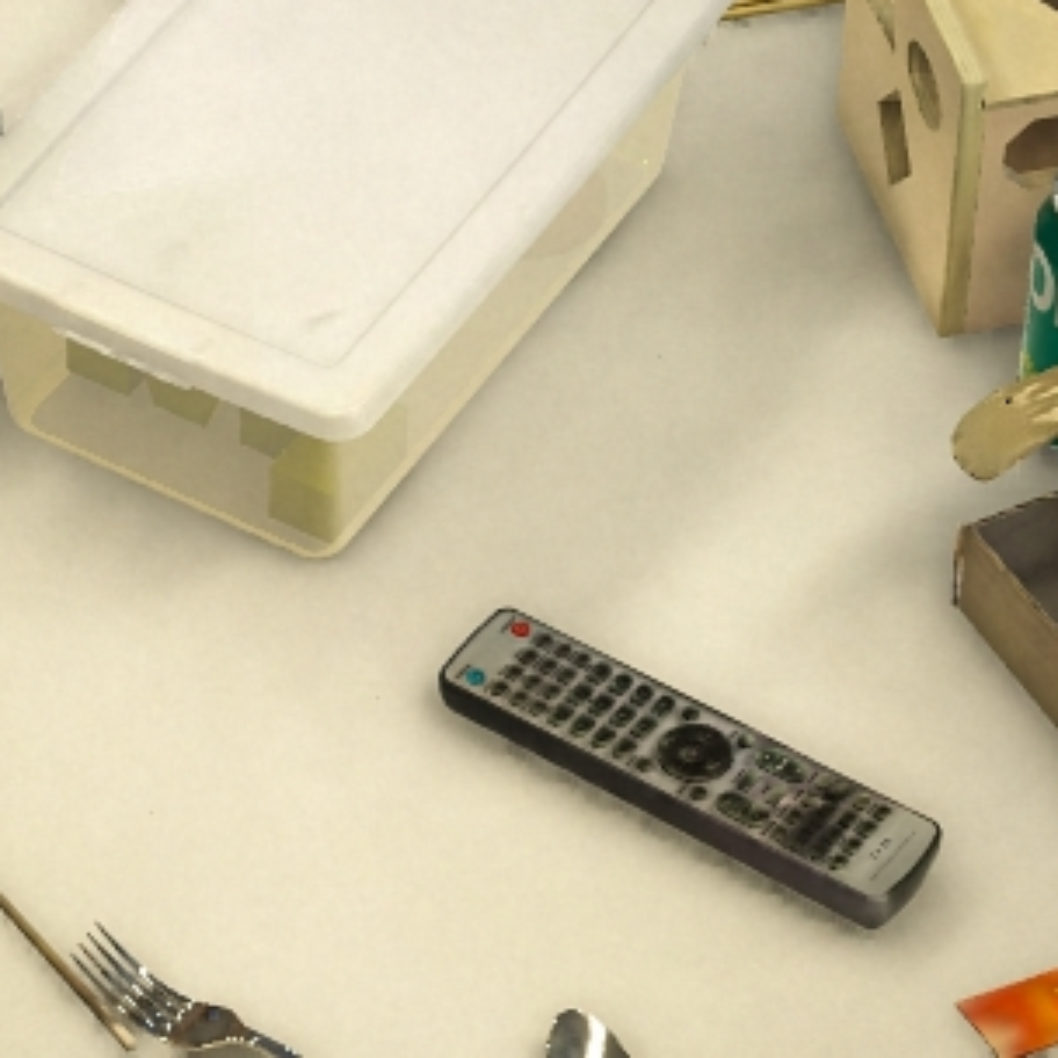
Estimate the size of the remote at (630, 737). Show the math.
Real size ≈ 20.9 cm
Edges: (456, 648), (921, 886)
Apparent size = √((921 - 456)² + (886 - 648)²) = 522 px
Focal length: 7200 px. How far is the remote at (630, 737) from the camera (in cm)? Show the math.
Depth = focal length × real size / apparent size = 7200 × 20.9 / 522 = 288.3 cm
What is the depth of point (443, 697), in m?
2.76
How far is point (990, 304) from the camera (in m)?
2.92
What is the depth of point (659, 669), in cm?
279.1
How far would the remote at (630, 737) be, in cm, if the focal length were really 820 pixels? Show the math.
Depth = focal length × real size / apparent size = 820 × 20.9 / 522 = 32.8 cm
